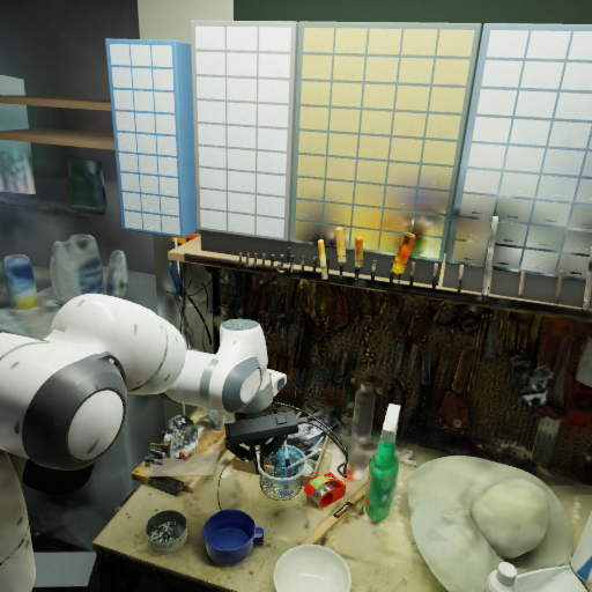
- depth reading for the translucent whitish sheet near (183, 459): 1.23 meters
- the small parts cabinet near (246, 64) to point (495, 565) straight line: 1.09 meters
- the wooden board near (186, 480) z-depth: 1.19 meters
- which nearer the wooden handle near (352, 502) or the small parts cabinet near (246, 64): the small parts cabinet
